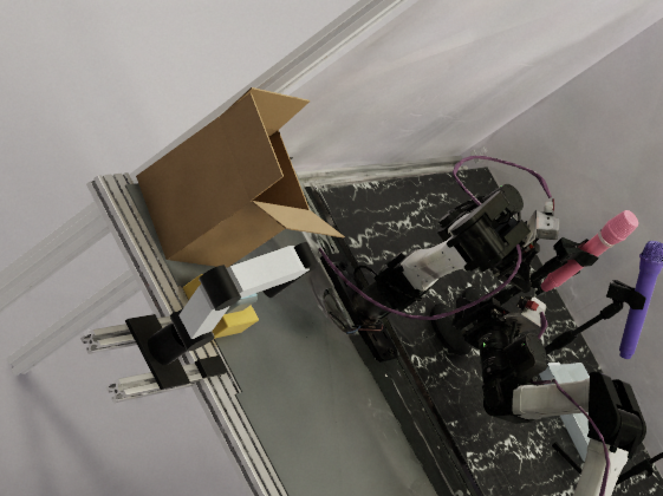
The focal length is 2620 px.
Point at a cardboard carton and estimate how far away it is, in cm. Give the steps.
Location: (212, 184)
Endpoints: (145, 202), (291, 163)
Apparent size = sqrt((291 - 145)**2 + (202 - 163)**2) = 151 px
True size ~ 25.9 cm
Distance = focal length * true size / apparent size = 2620 * 25.9 / 151 = 449.4 cm
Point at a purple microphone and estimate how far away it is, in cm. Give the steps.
Location: (631, 332)
Endpoints: (629, 358), (655, 240)
Apparent size = sqrt((655 - 629)**2 + (358 - 240)**2) = 121 px
True size ~ 23.9 cm
Distance = focal length * true size / apparent size = 2620 * 23.9 / 121 = 517.5 cm
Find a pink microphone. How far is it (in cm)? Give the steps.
Location: (628, 219)
Endpoints: (591, 253), (633, 214)
Apparent size = sqrt((633 - 591)**2 + (253 - 214)**2) = 57 px
True size ~ 10.8 cm
Distance = focal length * true size / apparent size = 2620 * 10.8 / 57 = 496.4 cm
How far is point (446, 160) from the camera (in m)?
5.463
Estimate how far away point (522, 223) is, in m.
4.561
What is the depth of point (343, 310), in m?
4.780
